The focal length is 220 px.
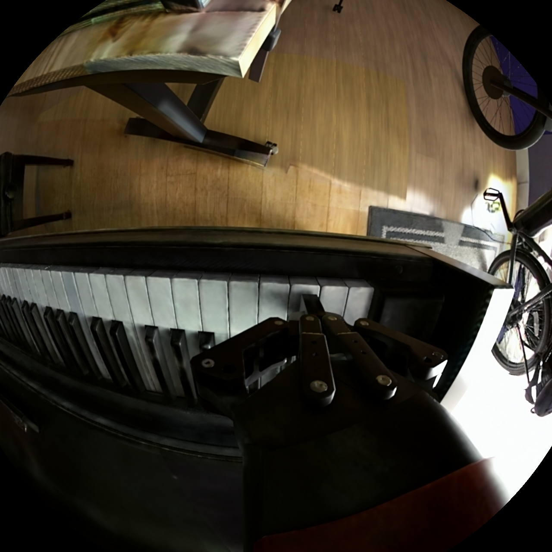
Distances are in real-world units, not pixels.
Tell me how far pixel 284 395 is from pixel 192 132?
73.5 cm

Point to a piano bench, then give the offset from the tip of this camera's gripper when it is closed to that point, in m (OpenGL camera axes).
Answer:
(60,216), offset (-1.125, 0.328, -0.558)

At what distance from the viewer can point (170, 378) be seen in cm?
20.0

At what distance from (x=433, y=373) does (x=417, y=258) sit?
0.138 meters

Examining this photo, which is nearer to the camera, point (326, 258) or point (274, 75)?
point (326, 258)

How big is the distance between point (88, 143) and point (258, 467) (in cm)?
137.0

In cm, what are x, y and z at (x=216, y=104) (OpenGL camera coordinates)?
(-24.8, 71.8, -71.7)

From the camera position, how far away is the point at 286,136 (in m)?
0.778

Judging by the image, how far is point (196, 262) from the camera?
0.588 ft

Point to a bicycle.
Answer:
[524,236]

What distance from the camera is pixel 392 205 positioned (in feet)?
2.862

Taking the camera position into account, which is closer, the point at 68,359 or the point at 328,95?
the point at 68,359

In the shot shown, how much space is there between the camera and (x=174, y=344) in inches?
6.74

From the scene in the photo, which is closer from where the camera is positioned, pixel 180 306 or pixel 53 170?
pixel 180 306

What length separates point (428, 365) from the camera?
8.0 centimetres

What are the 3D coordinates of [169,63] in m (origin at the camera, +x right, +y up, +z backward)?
(-0.099, 0.197, -0.122)

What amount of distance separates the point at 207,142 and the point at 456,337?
83.6cm

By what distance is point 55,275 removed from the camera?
157 millimetres

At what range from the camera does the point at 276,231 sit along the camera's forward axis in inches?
9.25
